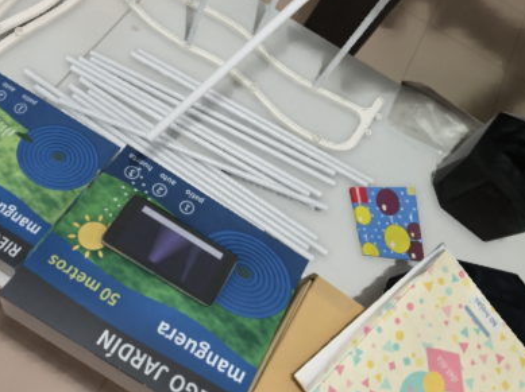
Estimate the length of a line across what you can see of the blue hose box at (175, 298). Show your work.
Actual size ≈ 31.5 cm
Edges: (58, 223), (264, 355)
Size in the image = √((264 - 58)² + (355 - 223)²) = 245 px
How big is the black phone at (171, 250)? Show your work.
Actual size ≈ 16.8 cm
Edges: (116, 216), (224, 284)
Size in the image = √((224 - 116)² + (284 - 216)²) = 128 px
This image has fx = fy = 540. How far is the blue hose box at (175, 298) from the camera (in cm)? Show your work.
Distance from the camera = focal length · actual size / size in the image = 540 · 31.5 / 245 = 69.4 cm
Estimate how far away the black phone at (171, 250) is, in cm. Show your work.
Distance from the camera = focal length · actual size / size in the image = 540 · 16.8 / 128 = 70.9 cm
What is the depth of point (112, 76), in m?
0.953
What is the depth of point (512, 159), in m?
0.857
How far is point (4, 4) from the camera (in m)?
0.969
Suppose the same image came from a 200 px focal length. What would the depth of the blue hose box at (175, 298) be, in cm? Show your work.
Distance from the camera = focal length · actual size / size in the image = 200 · 31.5 / 245 = 25.7 cm
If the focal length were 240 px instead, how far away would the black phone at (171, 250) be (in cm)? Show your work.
Distance from the camera = focal length · actual size / size in the image = 240 · 16.8 / 128 = 31.5 cm
